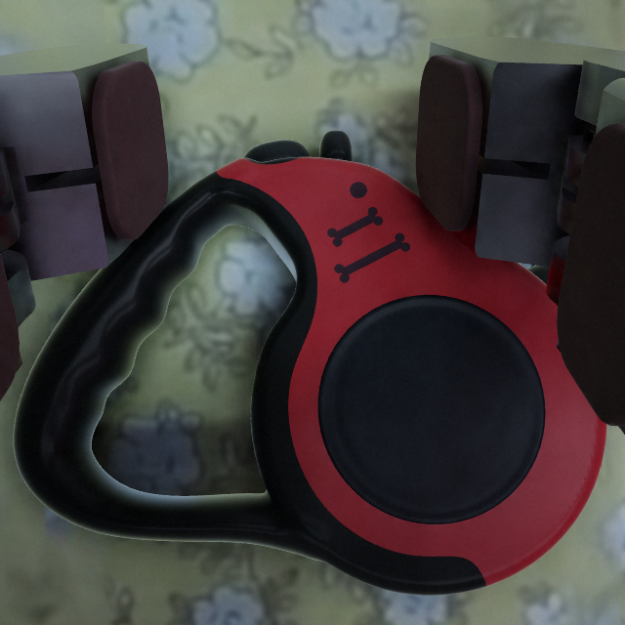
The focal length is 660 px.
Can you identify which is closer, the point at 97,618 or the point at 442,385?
the point at 442,385

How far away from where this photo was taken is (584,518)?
0.565 feet

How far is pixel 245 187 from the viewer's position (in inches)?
5.76

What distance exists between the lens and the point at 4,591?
0.519ft

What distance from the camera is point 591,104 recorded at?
89 millimetres

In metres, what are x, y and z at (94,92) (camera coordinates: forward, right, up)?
(0.107, -0.036, 0.036)

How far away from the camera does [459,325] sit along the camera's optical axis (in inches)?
5.43

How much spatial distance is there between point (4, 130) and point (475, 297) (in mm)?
94

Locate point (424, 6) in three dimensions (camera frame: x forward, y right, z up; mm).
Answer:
(177, 30, 83)

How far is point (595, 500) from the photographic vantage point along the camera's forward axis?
6.80 inches

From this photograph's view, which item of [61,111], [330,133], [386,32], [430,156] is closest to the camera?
[61,111]

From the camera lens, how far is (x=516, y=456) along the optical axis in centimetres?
13.4

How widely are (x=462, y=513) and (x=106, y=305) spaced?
0.09 meters

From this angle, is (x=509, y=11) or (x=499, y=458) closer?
(x=499, y=458)

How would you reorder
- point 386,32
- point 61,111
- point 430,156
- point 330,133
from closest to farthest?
point 61,111, point 430,156, point 330,133, point 386,32

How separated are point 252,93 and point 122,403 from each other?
87mm

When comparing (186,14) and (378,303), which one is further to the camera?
(186,14)

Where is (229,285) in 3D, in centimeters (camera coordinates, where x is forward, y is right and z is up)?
(16.8, -2.1, 0.7)

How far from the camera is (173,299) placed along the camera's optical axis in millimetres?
166

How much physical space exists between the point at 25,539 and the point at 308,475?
77mm

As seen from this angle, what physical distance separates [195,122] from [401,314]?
76 mm

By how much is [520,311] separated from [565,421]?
0.97 inches

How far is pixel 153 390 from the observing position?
6.47 inches
